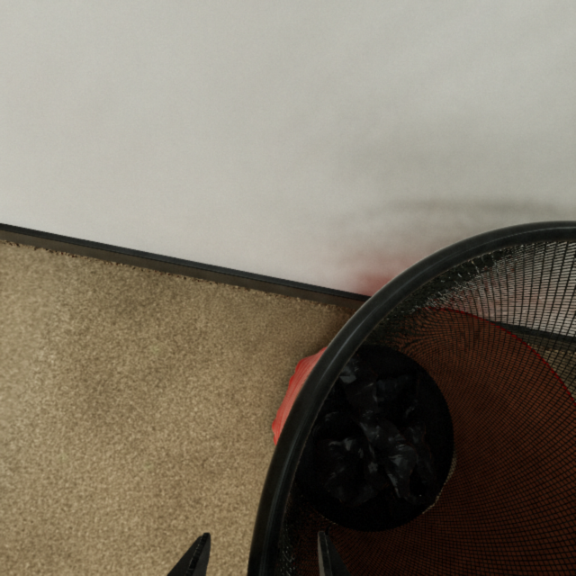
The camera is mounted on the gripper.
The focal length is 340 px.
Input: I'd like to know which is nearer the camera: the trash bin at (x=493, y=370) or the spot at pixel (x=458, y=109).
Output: spot at pixel (x=458, y=109)
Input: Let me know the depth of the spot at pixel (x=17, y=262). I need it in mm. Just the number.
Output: 367
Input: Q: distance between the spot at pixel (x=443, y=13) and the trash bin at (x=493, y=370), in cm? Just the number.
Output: 26.5
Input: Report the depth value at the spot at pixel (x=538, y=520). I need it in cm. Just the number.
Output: 24.4
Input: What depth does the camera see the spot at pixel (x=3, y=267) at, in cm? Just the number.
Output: 36.5
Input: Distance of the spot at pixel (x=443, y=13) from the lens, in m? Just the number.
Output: 0.088
